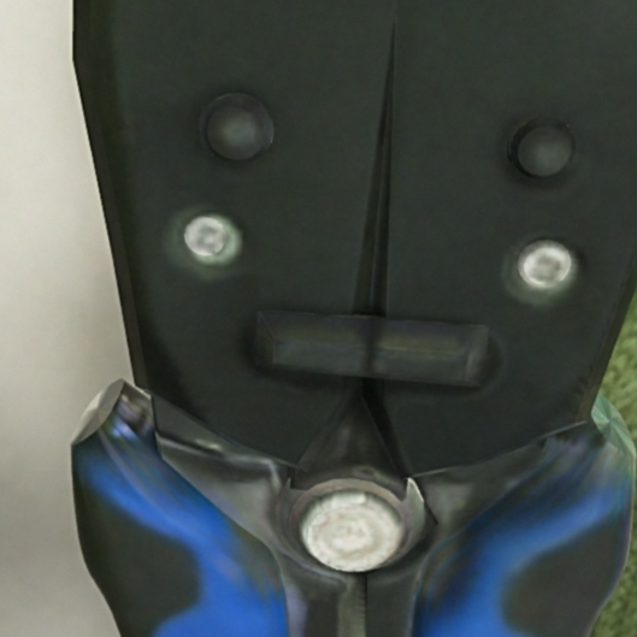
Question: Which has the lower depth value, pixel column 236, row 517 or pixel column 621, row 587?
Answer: pixel column 236, row 517

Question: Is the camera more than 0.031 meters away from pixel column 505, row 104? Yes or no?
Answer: yes

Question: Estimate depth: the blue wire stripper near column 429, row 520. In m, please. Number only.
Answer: 0.097

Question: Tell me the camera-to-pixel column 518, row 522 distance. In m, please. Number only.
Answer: 0.093

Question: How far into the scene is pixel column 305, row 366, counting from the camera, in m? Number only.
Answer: 0.080

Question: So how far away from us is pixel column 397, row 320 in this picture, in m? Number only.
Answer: 0.078

